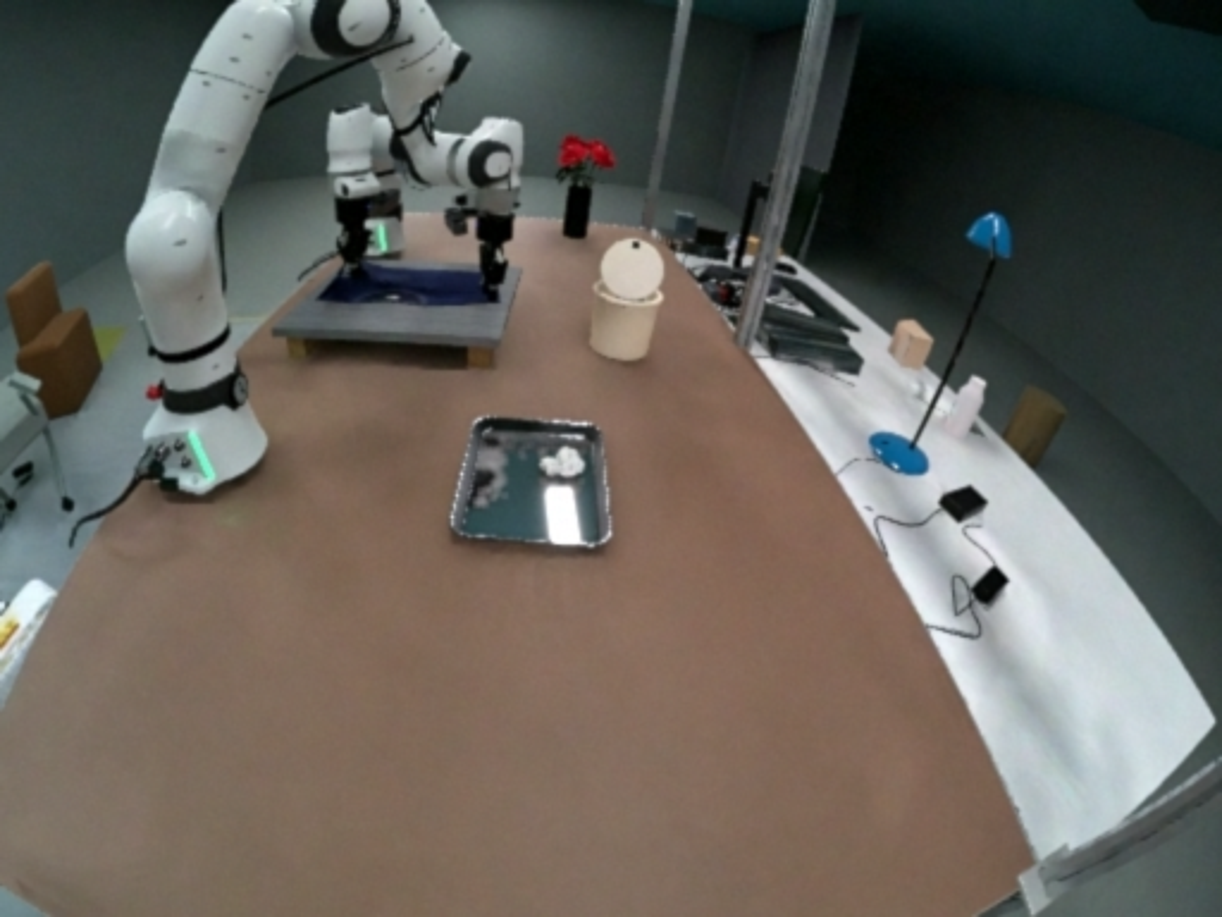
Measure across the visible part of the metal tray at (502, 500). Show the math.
Actual size: about 20.5 cm
Edge pixels: (460, 476), (608, 488)
Apparent size = sqrt((608 - 460)^2 + (488 - 476)^2) = 148 px
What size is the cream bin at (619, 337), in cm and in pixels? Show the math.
Actual size: about 24.6 cm
Edge pixels: (624, 360), (630, 238)
Apparent size = sqrt((630 - 624)^2 + (360 - 238)^2) = 122 px
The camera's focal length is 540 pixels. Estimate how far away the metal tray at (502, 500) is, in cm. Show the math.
Distance from the camera = focal length * actual size / apparent size = 540 * 20.5 / 148 = 74.8 cm
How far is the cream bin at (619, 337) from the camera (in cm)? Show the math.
Distance from the camera = focal length * actual size / apparent size = 540 * 24.6 / 122 = 108.9 cm
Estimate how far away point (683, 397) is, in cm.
100.5
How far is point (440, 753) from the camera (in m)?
0.426
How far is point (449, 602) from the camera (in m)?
0.566
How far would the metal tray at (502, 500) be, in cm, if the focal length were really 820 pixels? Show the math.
Distance from the camera = focal length * actual size / apparent size = 820 * 20.5 / 148 = 113.6 cm
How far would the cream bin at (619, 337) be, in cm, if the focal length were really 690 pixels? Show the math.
Distance from the camera = focal length * actual size / apparent size = 690 * 24.6 / 122 = 139.1 cm
